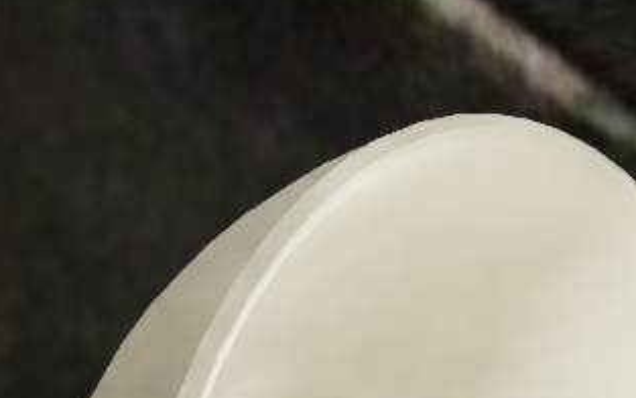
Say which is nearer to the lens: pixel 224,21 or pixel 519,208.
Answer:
pixel 519,208
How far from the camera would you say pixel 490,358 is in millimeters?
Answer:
180
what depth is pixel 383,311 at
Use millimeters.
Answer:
171
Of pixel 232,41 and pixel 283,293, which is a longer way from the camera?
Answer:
pixel 232,41
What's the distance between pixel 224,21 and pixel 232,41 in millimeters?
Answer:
4
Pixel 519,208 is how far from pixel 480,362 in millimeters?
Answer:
30
